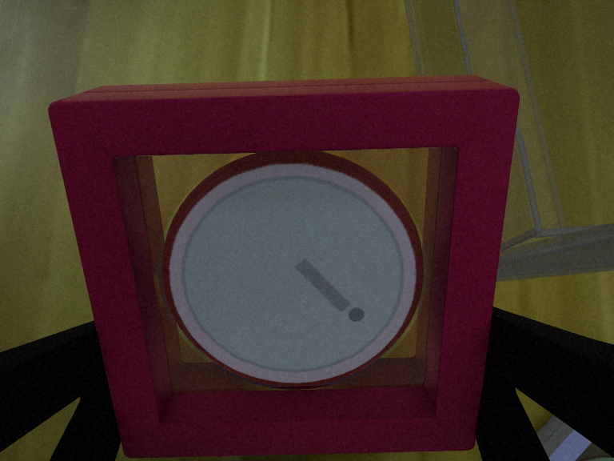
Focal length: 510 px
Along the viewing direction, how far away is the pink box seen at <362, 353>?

3.8 inches

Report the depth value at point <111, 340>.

3.4 inches

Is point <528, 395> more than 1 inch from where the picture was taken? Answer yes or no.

Yes

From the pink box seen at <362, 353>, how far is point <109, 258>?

1.9 inches

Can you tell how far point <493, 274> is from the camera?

3.2 inches

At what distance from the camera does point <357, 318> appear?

3.7 inches

